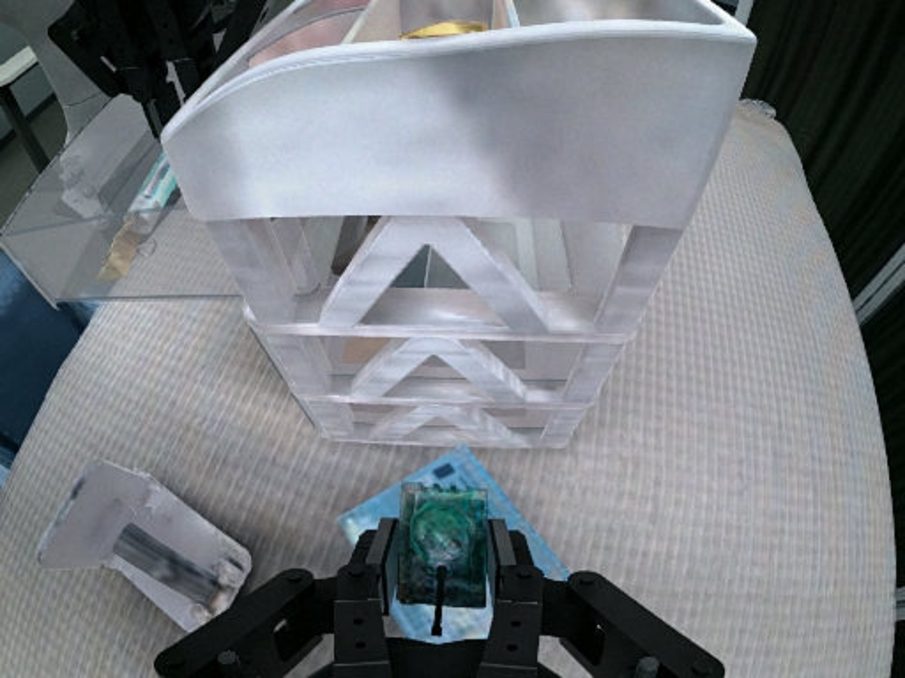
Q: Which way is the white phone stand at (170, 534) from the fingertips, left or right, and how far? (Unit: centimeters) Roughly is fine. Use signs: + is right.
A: -17
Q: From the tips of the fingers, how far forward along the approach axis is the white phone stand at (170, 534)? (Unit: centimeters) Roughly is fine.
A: 6
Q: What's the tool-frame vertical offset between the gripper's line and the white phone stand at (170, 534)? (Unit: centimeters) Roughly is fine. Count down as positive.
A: 5
